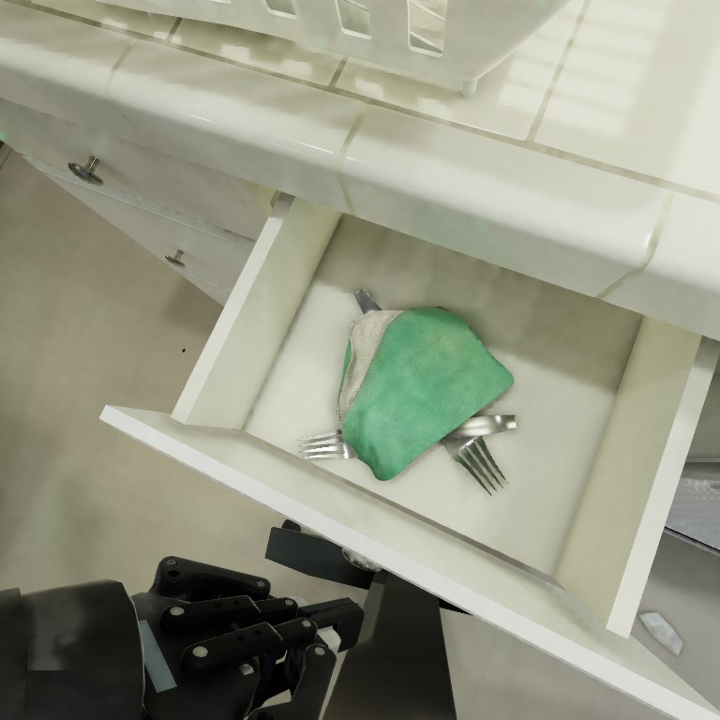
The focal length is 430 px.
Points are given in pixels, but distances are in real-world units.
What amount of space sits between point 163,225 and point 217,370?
0.325 meters

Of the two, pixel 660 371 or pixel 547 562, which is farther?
pixel 547 562

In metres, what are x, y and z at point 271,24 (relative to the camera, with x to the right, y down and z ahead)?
(-0.047, -0.179, 0.229)

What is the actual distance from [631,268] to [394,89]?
15.3 centimetres

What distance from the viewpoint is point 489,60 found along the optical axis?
0.191 meters

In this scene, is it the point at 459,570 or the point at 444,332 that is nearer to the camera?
the point at 459,570

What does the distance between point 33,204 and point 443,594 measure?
5.633 feet

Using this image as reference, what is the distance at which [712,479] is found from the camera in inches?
12.43

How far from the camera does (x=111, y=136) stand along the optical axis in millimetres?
345

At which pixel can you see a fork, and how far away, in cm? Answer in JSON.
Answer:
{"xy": [451, 444], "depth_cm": 35.9}

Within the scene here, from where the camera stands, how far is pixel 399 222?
258 millimetres

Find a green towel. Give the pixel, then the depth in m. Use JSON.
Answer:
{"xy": [418, 399], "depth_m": 0.346}

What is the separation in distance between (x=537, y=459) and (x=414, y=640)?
403 mm

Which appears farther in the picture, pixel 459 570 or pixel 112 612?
pixel 459 570

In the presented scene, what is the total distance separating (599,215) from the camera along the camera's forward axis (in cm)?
20.1

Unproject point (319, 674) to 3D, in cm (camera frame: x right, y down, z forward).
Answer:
(-1.7, 12.9, 17.6)

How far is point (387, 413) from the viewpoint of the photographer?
351 mm

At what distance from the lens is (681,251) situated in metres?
0.193

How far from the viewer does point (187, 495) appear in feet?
3.722
